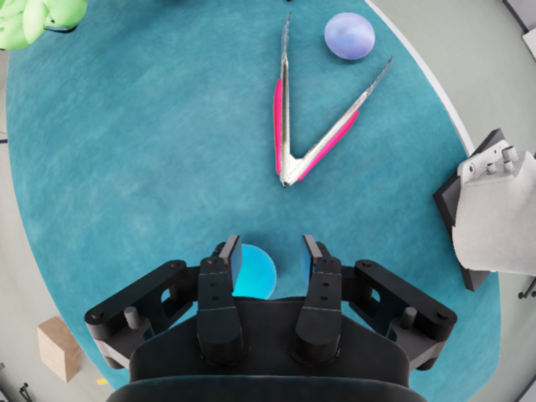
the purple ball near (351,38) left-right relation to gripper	right
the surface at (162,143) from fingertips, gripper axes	left by 13cm; up by 8cm; forward by 11cm
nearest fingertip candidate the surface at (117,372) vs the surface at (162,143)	the surface at (162,143)
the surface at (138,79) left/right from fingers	left by 17cm
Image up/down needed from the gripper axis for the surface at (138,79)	up
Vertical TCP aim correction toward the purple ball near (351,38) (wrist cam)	up
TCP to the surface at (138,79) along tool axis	13cm
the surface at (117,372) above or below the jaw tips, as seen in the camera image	below
